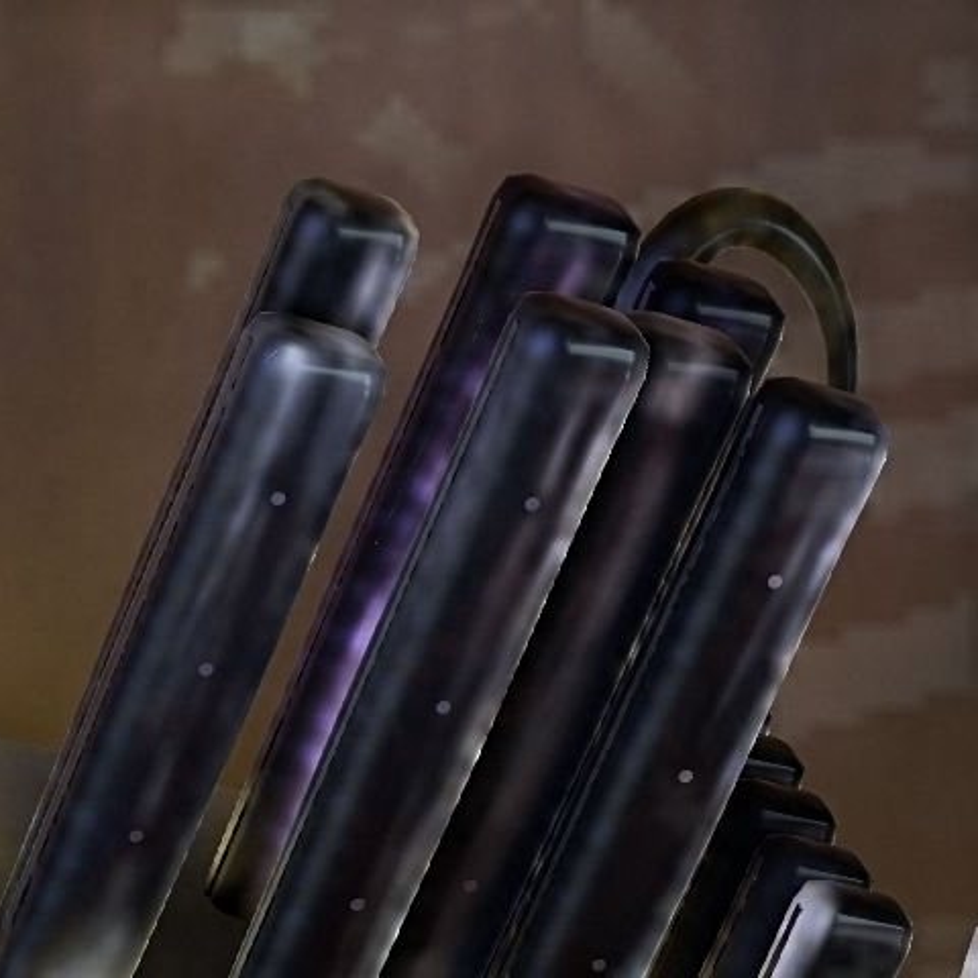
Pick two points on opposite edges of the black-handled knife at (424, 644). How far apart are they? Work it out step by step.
True span ≈ 1.9 cm
Edges: (377, 624), (511, 682)
Apparent span = √((511 - 377)² + (682 - 624)²) = 146 px
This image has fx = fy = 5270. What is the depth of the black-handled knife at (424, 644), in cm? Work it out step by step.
Distance = focal length · true span / apparent span = 5270 · 1.9 / 146 = 68.6 cm
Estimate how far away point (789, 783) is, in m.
0.771
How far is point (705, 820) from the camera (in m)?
0.709
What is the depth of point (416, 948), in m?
0.728
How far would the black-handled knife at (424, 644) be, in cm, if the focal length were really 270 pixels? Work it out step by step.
Distance = focal length · true span / apparent span = 270 · 1.9 / 146 = 3.5 cm
